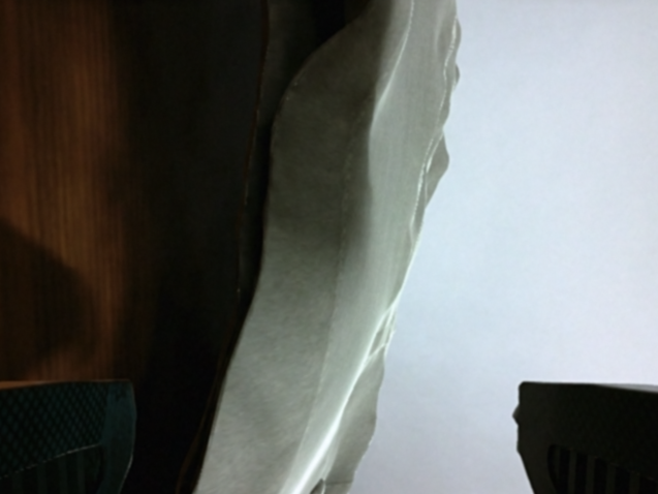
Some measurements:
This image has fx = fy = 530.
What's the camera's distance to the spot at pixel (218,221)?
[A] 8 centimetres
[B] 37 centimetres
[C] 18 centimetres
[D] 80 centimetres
C
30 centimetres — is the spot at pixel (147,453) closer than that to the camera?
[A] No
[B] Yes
B
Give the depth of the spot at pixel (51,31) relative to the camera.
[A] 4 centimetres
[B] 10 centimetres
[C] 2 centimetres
B
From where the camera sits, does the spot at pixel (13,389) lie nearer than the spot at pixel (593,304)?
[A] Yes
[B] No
A
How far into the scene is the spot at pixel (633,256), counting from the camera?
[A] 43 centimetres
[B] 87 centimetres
A
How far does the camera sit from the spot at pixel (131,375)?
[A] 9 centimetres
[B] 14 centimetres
B
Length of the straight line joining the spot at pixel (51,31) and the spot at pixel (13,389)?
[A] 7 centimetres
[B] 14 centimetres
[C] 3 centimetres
A
